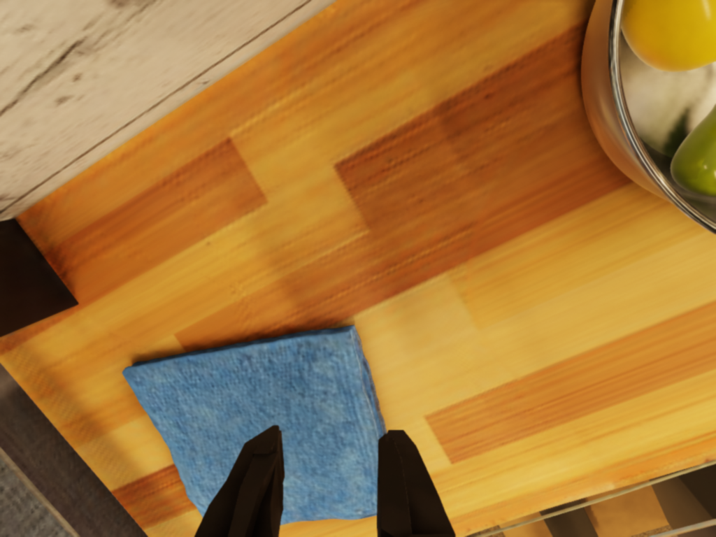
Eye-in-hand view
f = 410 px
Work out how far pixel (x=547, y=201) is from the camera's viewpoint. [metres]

It's roughly 0.16 m from the lens.

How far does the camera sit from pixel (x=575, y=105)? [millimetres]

Its depth is about 148 mm.

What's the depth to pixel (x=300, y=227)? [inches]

I'd say 7 in.

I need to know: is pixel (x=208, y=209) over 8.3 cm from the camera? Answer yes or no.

yes

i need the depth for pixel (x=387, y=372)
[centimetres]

19 cm.

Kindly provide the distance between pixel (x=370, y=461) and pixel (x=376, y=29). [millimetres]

Approximately 180 mm.

